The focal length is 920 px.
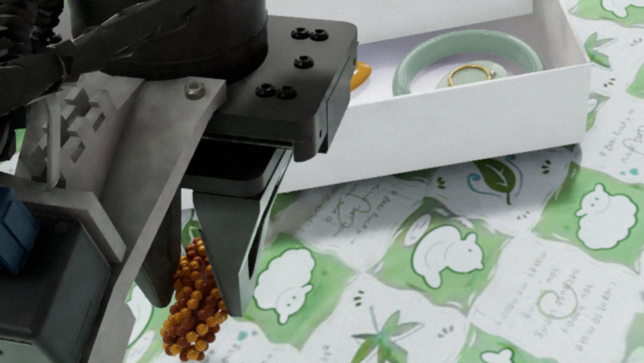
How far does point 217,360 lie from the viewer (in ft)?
1.175

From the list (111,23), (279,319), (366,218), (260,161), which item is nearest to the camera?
(111,23)

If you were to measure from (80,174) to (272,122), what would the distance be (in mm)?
53

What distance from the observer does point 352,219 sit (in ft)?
1.310

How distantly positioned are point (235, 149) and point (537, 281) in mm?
150

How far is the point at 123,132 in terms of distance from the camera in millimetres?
241

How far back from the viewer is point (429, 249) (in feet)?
1.250

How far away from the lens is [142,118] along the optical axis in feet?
0.796

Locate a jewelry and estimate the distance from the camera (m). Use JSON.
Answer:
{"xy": [489, 74], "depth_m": 0.430}

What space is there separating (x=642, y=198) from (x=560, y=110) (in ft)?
0.163

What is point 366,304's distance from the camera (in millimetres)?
366

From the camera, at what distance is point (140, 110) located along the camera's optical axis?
0.802ft

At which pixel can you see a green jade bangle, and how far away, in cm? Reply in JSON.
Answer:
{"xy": [486, 39], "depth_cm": 44.5}

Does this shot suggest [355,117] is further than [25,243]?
Yes

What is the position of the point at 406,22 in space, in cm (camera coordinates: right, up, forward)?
(4.2, 8.0, 46.6)

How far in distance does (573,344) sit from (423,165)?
0.108 metres

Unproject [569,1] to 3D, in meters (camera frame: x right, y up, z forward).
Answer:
(0.130, 0.094, 0.485)

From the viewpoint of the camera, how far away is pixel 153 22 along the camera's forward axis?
0.565 ft

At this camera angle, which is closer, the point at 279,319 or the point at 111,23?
the point at 111,23
